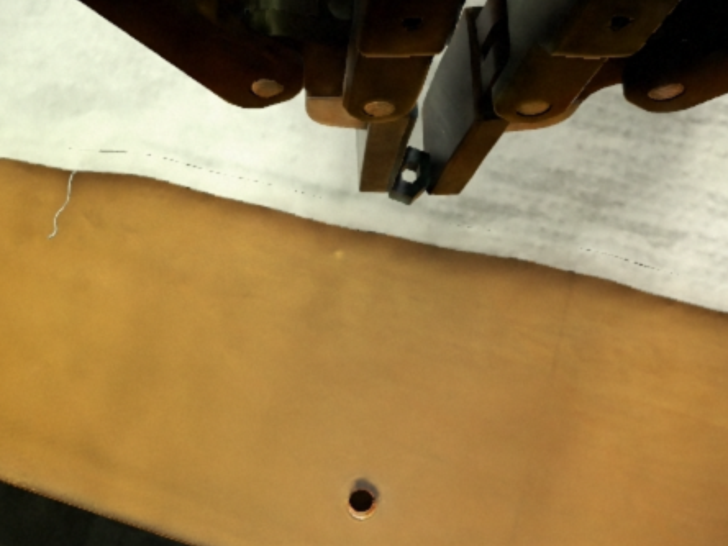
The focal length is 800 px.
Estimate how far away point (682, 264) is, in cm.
21.7
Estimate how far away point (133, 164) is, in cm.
24.4
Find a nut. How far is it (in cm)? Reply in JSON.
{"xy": [417, 156], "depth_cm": 16.8}
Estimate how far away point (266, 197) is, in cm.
23.6
